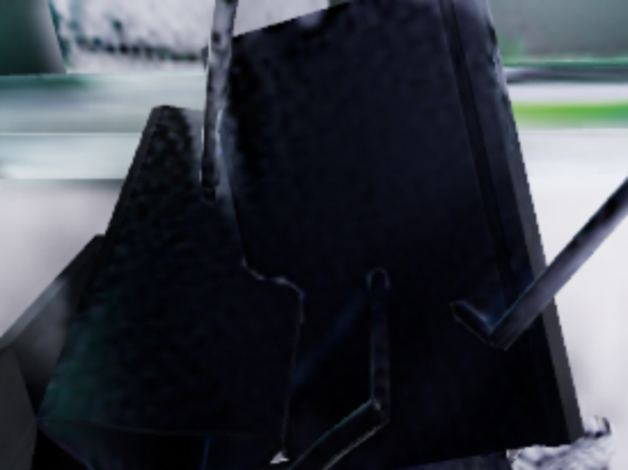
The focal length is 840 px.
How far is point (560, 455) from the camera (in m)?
0.134
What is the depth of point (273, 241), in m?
0.094
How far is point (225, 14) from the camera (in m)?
0.085
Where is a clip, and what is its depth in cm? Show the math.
Location: (289, 269)
Edges: (128, 168), (570, 369)
Apparent size = sqrt((570 - 128)^2 + (369 - 168)^2) = 486 px
Physical size: about 5.9 cm
Depth = focal length * physical size / apparent size = 840 * 5.9 / 486 = 10.2 cm
